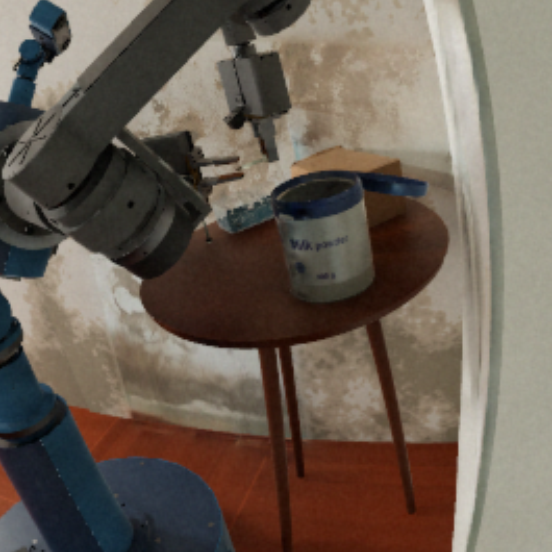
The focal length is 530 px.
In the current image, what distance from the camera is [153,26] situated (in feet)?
1.247

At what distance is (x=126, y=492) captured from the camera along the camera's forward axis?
1.157 meters

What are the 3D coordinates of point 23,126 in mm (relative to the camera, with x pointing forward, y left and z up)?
(580, 306, 181)

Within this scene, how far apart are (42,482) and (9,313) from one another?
1.067 ft

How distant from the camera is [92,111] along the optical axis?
395 millimetres

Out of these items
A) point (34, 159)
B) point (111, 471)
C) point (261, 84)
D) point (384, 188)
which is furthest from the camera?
point (111, 471)

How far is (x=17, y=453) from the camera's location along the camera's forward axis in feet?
2.592

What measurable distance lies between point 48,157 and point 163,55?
0.412ft

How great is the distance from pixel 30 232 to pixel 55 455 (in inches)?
17.13

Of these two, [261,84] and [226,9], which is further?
[261,84]

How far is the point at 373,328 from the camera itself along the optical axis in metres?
1.019

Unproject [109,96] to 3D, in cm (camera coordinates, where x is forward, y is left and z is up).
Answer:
(39.5, 13.2, 14.4)

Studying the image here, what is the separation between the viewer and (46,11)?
2.161 ft

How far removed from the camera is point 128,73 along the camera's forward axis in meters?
0.392

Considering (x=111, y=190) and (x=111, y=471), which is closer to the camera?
(x=111, y=190)

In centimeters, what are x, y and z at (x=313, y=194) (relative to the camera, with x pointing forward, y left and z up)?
(83.5, -6.0, 12.6)

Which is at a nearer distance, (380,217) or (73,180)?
(73,180)

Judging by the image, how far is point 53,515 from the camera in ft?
2.827

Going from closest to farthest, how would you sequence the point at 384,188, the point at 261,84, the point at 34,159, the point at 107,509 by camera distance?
the point at 34,159 → the point at 261,84 → the point at 384,188 → the point at 107,509

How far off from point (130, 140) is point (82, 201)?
6.7cm

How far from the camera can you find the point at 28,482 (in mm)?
822

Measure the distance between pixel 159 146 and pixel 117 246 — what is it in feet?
1.202

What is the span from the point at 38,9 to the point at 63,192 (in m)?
0.440
